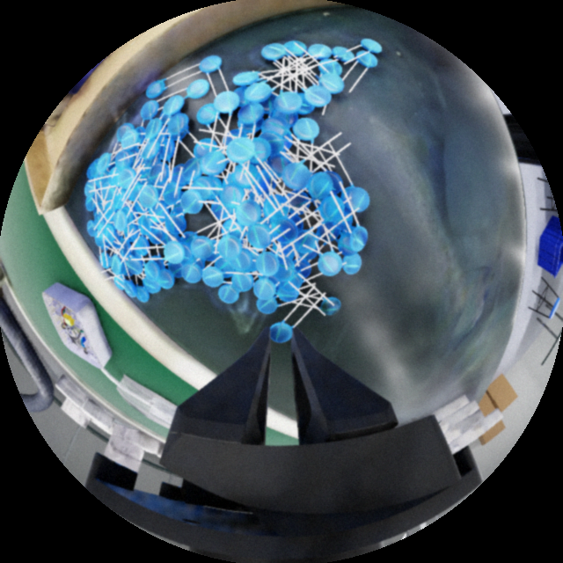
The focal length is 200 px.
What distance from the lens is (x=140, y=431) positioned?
1.072 ft

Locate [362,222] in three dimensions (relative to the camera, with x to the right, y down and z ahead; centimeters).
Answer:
(4.7, -3.5, 10.4)

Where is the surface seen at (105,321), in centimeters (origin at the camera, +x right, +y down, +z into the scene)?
(-19.8, 4.5, 15.4)

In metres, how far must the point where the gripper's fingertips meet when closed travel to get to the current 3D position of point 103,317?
0.20

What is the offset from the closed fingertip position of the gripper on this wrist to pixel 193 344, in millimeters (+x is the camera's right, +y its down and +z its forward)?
(-75, 22, 36)

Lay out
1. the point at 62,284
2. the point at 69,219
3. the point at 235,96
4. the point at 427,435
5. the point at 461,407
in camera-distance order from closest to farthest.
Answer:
the point at 427,435, the point at 235,96, the point at 69,219, the point at 62,284, the point at 461,407

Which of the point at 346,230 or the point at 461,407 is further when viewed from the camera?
the point at 461,407

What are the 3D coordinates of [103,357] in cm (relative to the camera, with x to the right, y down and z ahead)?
(-21.5, 9.2, 15.5)

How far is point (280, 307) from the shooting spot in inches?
5.14

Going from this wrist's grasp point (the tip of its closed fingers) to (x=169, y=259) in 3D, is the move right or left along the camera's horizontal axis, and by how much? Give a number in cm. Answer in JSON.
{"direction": "left", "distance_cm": 6.5}

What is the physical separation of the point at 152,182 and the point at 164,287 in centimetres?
6.7

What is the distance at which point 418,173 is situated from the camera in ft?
0.29

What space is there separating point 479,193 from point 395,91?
0.333ft

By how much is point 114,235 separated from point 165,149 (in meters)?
0.07

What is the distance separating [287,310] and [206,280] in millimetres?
56

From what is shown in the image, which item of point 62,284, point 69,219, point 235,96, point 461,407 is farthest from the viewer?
point 461,407

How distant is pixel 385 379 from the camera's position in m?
0.18

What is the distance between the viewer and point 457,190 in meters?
0.09

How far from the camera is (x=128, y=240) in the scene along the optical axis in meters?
0.10

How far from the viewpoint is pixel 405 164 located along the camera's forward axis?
86mm

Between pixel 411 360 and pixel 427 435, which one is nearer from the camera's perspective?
pixel 427 435

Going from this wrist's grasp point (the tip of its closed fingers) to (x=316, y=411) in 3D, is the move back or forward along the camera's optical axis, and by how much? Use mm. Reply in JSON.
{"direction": "back", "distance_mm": 66}

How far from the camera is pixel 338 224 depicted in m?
0.10

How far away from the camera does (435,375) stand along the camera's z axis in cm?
18.5

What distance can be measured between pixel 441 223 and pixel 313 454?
0.486 ft

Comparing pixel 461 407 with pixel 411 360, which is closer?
pixel 411 360

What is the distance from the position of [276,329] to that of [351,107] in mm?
133
